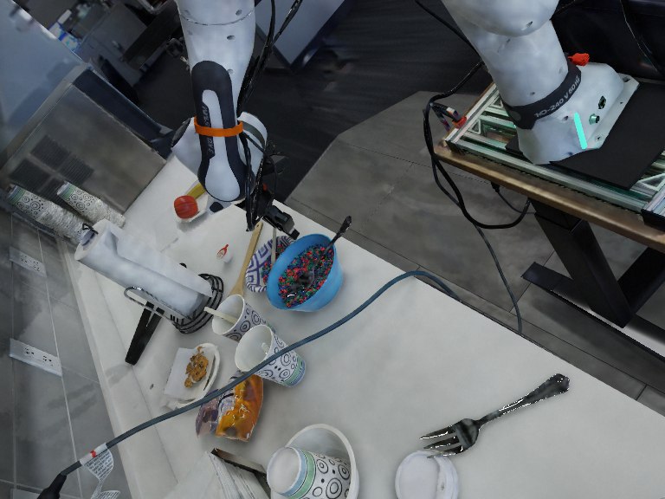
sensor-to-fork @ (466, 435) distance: 64.8 centimeters.
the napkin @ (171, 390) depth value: 105.3 centimeters.
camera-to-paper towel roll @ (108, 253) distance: 101.6 centimeters.
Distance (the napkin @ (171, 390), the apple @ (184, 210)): 63.6 centimeters.
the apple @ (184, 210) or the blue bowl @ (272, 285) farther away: The apple.
